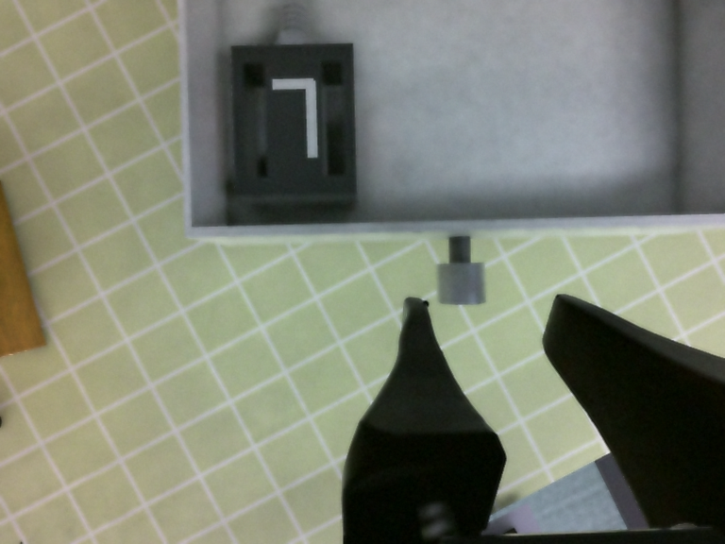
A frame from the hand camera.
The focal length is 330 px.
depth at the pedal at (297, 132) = 13.9 centimetres.
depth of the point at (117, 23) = 24.9 centimetres.
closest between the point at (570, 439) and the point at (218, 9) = The point at (218, 9).
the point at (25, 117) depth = 25.0 centimetres.
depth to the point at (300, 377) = 25.2 centimetres.
